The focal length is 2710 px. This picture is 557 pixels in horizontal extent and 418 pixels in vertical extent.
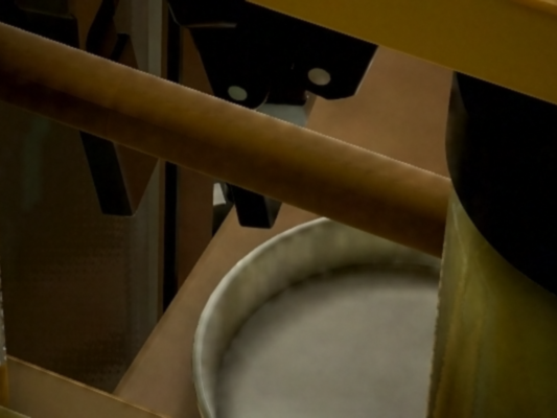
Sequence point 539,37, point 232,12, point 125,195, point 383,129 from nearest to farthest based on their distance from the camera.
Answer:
point 539,37, point 232,12, point 125,195, point 383,129

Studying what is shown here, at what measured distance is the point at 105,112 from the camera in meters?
0.34

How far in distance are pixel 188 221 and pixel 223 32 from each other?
2.614ft

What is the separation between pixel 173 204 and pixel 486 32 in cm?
108.1

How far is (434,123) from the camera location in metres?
0.69

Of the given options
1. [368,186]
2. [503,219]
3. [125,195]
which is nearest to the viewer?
[503,219]

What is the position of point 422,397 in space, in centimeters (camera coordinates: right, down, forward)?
(3.3, 4.3, 62.1)

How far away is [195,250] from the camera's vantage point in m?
1.37

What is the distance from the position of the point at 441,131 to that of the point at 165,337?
0.318 ft

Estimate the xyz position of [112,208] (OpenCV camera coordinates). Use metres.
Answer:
(-0.036, 0.000, 0.594)

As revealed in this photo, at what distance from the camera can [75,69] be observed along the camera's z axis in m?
0.35

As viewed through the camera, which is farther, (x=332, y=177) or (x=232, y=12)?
(x=232, y=12)

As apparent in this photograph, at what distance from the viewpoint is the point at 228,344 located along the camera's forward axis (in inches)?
24.77

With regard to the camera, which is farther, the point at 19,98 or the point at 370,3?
the point at 19,98

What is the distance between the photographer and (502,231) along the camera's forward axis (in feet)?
0.85

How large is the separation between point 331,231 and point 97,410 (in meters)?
0.28

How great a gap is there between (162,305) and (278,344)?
721mm

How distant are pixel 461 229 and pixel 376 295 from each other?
0.37 m

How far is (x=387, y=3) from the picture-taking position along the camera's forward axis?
0.24 meters

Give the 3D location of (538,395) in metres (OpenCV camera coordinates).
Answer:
(0.026, 0.019, 0.270)

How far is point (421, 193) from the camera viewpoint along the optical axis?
13.16 inches

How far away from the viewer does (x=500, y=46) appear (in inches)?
9.22

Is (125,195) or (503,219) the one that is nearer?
(503,219)
